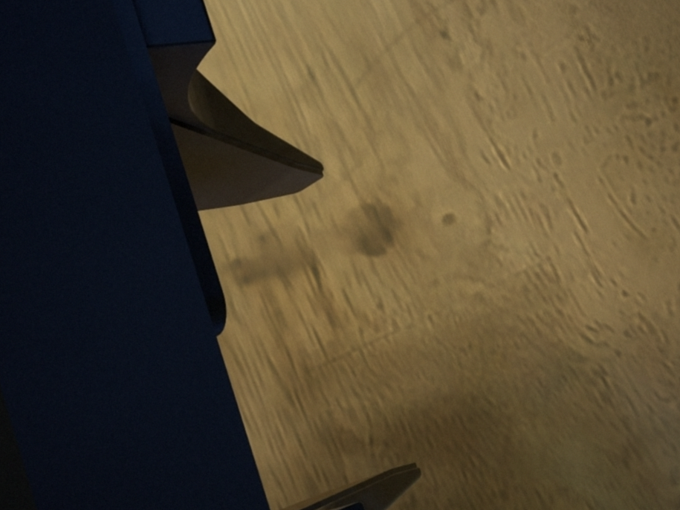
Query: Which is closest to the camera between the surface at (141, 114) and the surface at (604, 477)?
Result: the surface at (141, 114)
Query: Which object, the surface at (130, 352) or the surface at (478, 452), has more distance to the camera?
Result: the surface at (478, 452)
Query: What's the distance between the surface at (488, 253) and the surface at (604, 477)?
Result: 6.0 centimeters
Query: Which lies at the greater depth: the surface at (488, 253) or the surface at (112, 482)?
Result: the surface at (488, 253)
